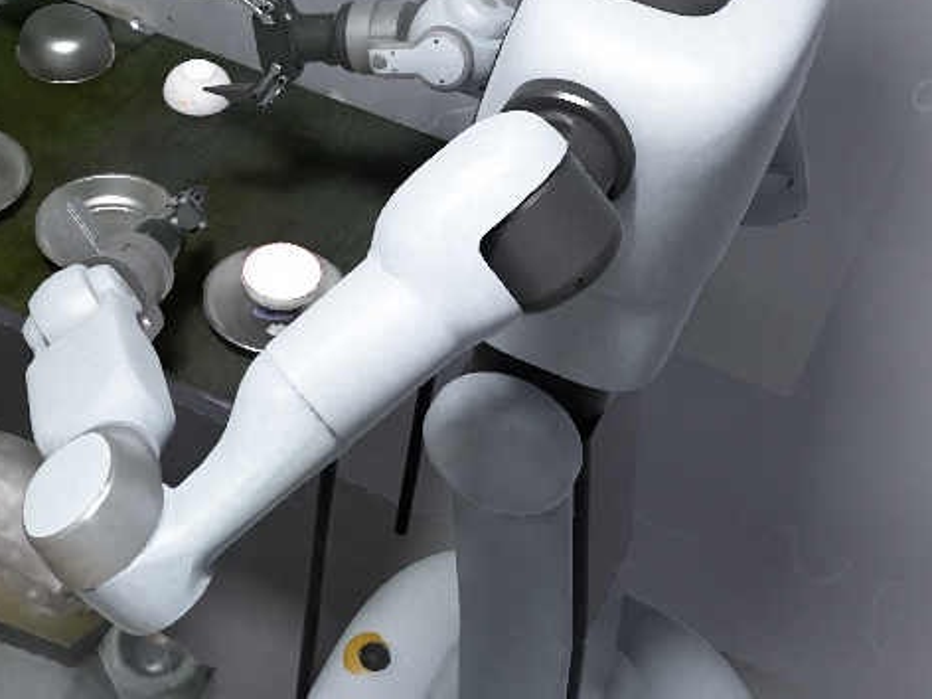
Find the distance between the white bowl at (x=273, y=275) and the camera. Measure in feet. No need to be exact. Approximately 6 feet.
